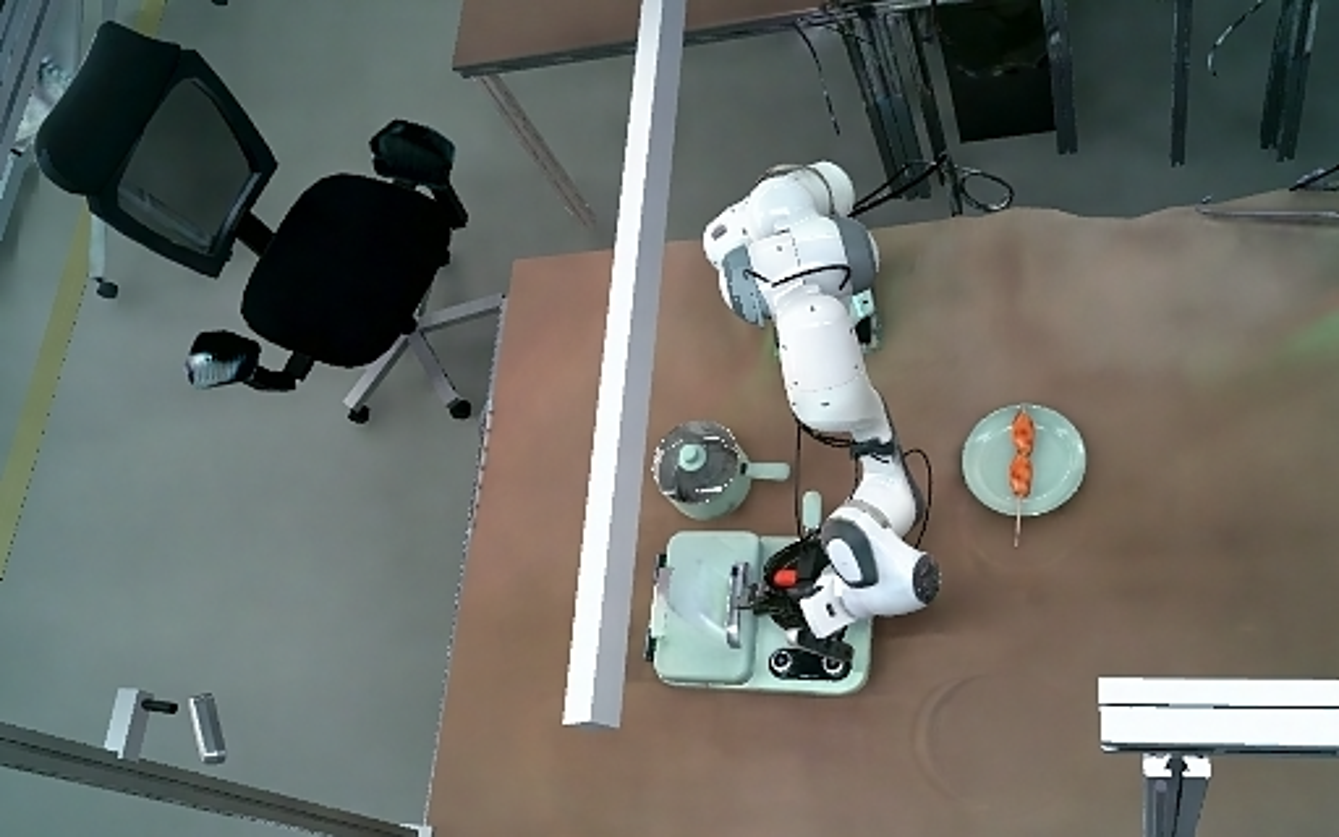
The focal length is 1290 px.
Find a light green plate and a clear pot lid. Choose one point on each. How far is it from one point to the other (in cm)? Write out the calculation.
Light green plate: pixel (1063, 479), depth ≈ 211.9 cm
Clear pot lid: pixel (710, 453), depth ≈ 223.0 cm
Gap in the image plane ≈ 57.9 cm
Depth gap = 223.0 - 211.9 = 11.1 cm
Straight-line distance = √(gap in the image plane² + depth gap²) = √(57.9² + 11.1²) = 59.0 cm
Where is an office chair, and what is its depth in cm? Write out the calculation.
Position in the image: (173, 147)
Edges: (37, 165), (488, 316)
Size in the image = √((488 - 37)² + (316 - 165)²) = 476 px
Actual size ≈ 116.9 cm
Depth = focal length × actual size / size in the image = 1290 × 116.9 / 476 = 316.8 cm
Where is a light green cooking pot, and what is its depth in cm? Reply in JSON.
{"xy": [736, 487], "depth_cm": 224.5}
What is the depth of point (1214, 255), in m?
2.20
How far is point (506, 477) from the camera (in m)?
2.48
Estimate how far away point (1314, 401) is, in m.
2.05
